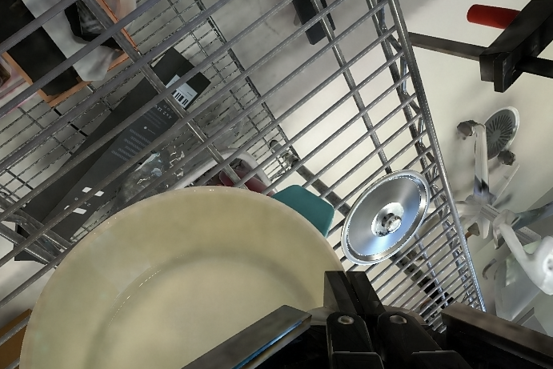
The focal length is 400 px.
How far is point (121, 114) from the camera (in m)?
0.740
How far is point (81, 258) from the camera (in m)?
0.172
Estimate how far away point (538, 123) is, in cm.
174.1
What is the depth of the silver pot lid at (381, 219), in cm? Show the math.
Physical span: about 9.8 cm
Endpoints: (345, 256), (424, 177)
Span in pixels = sqrt((424 - 345)^2 + (256 - 177)^2) = 112 px
Distance from the camera = focal length * physical span / span in pixels = 400 * 9.8 / 112 = 35.0 cm
